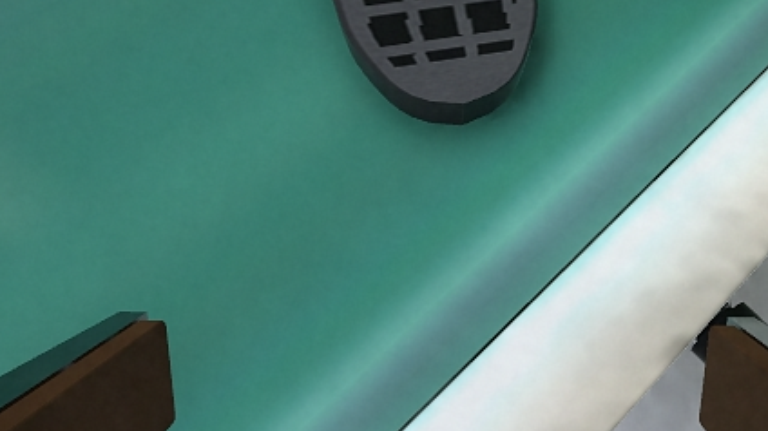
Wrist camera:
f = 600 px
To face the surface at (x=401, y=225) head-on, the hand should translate 1.2 cm left and 0.7 cm up.
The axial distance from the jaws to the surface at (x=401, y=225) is 7.6 cm.
